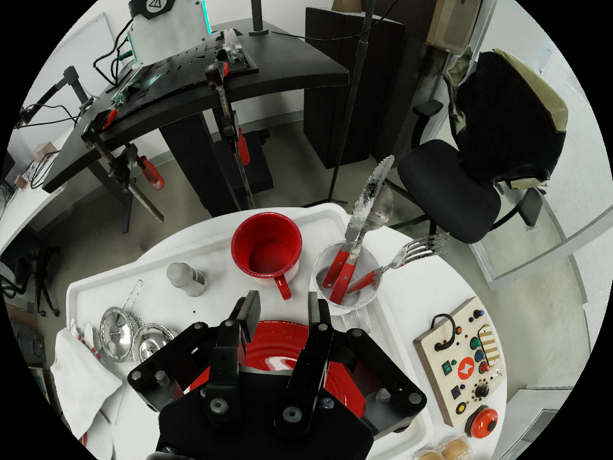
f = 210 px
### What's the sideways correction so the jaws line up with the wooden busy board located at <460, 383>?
0.265 metres right

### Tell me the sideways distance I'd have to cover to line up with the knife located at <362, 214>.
0.075 metres right

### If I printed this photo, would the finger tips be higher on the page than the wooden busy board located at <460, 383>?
yes

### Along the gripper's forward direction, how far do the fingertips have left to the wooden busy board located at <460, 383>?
0.007 metres

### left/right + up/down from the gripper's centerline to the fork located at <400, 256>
0.105 metres right / 0.020 metres up

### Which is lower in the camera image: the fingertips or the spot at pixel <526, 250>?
the fingertips

